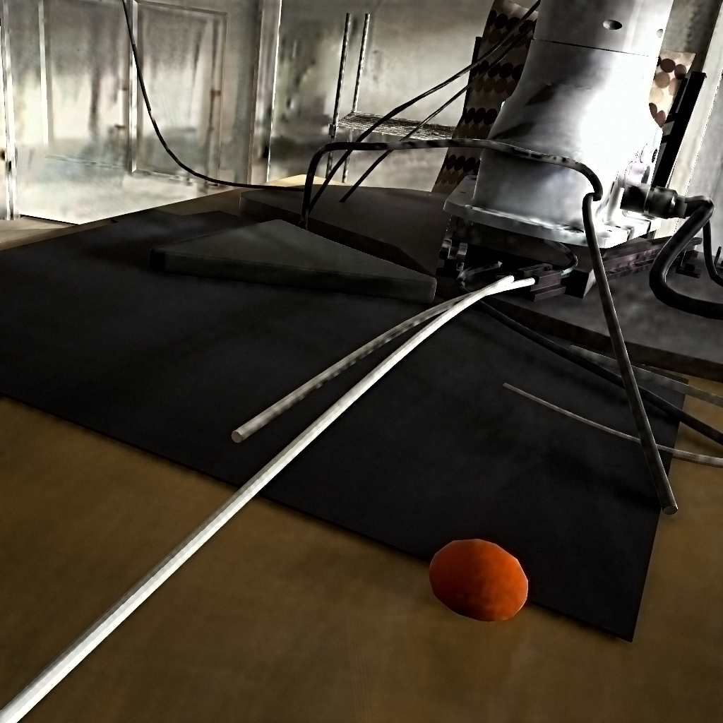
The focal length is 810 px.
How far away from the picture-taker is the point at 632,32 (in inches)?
25.93

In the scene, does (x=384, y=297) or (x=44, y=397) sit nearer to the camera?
(x=44, y=397)

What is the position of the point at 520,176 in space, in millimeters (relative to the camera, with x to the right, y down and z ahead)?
(126, -147, 644)

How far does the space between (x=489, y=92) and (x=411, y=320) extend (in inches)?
49.91

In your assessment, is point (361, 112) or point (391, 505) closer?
point (391, 505)

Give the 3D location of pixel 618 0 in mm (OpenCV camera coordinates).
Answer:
(205, -288, 648)

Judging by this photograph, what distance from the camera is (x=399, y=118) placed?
106.79 inches

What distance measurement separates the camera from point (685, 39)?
256.9 centimetres

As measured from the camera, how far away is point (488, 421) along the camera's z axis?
0.438 m

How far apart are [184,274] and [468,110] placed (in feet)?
3.980

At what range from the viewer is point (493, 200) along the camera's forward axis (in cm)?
65.9

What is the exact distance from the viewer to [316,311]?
55.6 centimetres

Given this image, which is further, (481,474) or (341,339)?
(341,339)

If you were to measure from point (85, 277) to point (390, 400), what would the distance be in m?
0.247

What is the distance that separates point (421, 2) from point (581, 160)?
2256 mm

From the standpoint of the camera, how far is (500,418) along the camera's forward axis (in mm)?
443

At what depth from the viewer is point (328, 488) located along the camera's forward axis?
0.355 m
